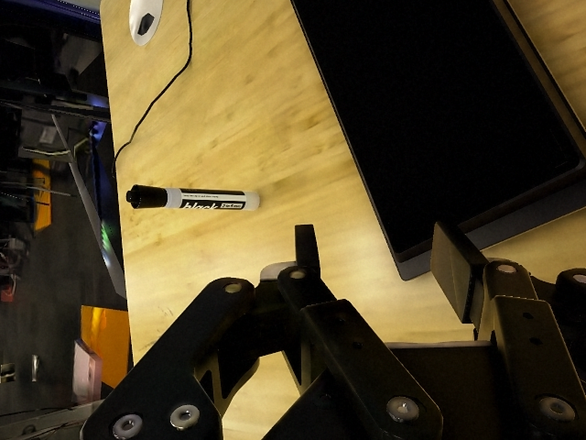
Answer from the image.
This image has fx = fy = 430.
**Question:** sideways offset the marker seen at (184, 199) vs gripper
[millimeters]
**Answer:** left: 118 mm

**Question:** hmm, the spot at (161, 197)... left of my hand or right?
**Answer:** left

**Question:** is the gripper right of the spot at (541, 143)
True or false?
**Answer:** false

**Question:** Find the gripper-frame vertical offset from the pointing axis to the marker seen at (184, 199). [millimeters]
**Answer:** down: 42 mm

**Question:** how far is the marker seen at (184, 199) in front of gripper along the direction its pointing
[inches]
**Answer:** 7 in

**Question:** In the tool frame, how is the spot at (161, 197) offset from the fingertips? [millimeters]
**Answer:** left: 132 mm, down: 36 mm, forward: 158 mm

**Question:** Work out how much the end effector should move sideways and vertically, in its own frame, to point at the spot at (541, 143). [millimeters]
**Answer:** right: 90 mm, up: 29 mm

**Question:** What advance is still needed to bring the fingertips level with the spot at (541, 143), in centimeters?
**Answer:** 5 cm

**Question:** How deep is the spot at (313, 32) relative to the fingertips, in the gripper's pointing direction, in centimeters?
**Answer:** 20 cm

